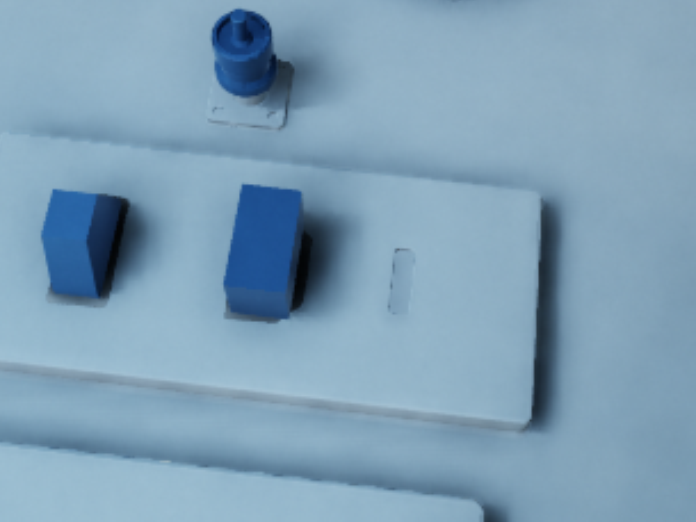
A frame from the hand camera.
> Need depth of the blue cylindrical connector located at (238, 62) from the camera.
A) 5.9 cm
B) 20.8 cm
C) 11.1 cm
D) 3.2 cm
B) 20.8 cm
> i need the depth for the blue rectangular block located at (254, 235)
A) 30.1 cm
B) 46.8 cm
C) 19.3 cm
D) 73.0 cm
C) 19.3 cm
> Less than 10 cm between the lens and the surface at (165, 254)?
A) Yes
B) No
B) No
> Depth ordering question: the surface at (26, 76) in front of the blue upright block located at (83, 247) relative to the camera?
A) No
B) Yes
A) No
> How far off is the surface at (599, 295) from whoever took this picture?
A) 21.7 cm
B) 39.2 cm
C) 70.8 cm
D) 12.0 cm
A) 21.7 cm
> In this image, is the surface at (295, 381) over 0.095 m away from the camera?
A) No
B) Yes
B) Yes
